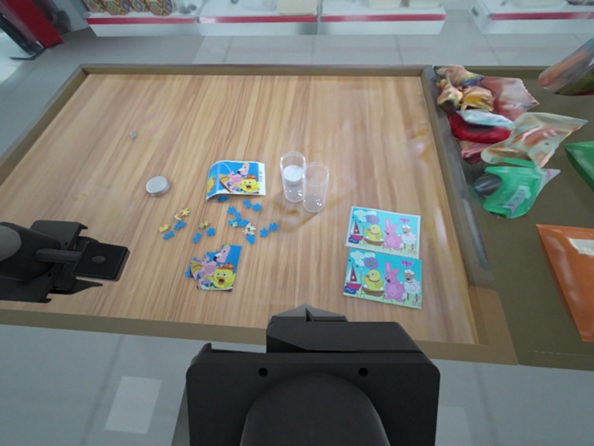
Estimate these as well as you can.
how much do we translate the arm in the plane at right angles to the fingers to target the printed picture card at (396,226)
Report lengths in centimetres. Roughly is fine. Answer: Right: 22 centimeters / up: 3 centimeters.
Horizontal alignment with the clear plastic jar at (320,174) requires moving which way, left or right? Answer: Right.
Does the point at (397,268) lie on the left-hand or right-hand side of the gripper? Answer: Right.
Is the gripper more to the left than the point at (276,176) is? Answer: No.
How should the jaws travel relative to themselves to get to the point at (54,241)? Report lengths in centimetres. Roughly is fine. Answer: Left: 31 centimeters / up: 4 centimeters / forward: 9 centimeters.
